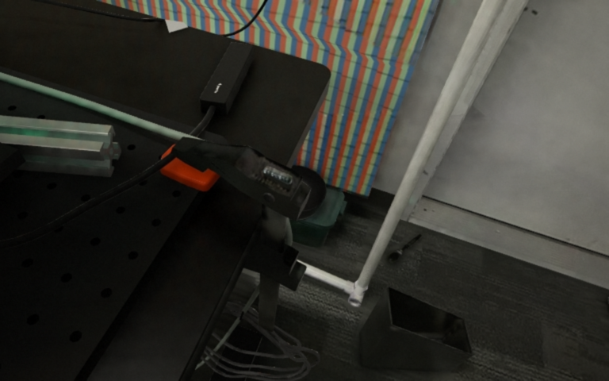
dist the black open-top container at 392,327 to the black hub at 231,59 (metres): 0.70
Euclidean distance pixel 222,193 to pixel 509,265 (metres): 1.34
far object the black open-top container at 392,327 vs the black hub at 231,59: black open-top container
nearer the camera, pixel 244,240 or pixel 461,228: pixel 244,240
pixel 352,213 depth beyond pixel 222,193 (metres): 1.13
pixel 352,213 to pixel 531,290 straight line (metres): 0.64
